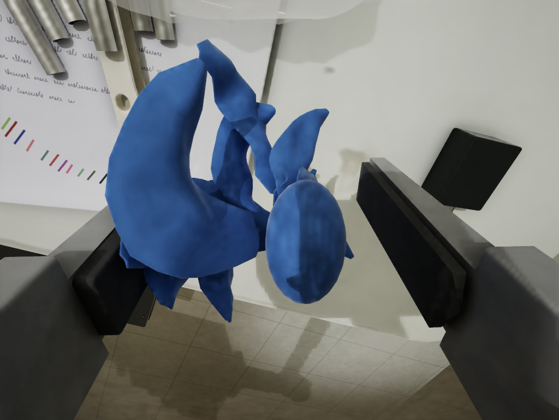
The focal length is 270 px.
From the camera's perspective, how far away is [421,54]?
0.580 ft

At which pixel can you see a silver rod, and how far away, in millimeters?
[99, 25], 133 millimeters

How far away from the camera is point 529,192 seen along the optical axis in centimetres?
23.2

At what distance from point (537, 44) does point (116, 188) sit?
0.258 meters

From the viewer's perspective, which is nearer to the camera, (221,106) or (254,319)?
(221,106)

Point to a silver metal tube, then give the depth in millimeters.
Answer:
[69,10], 144 millimeters

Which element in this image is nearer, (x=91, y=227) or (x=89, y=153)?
(x=91, y=227)

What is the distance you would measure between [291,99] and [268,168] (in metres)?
0.139

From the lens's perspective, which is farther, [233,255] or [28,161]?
[28,161]

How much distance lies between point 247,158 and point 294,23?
0.089m

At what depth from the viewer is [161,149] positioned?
0.038 metres

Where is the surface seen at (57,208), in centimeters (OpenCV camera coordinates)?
(-18.8, -0.1, 22.7)

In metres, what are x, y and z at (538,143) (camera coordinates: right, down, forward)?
(0.202, -0.052, 0.210)

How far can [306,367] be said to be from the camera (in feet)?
5.734

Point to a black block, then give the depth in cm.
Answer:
[470,171], 19.2 cm

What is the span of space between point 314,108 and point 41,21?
16.3 cm

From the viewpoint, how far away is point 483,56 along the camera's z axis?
0.178m

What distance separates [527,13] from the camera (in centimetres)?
16.7

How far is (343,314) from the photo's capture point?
0.307 meters

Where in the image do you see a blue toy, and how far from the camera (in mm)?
[169,202], 41 mm

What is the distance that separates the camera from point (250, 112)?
6.7cm
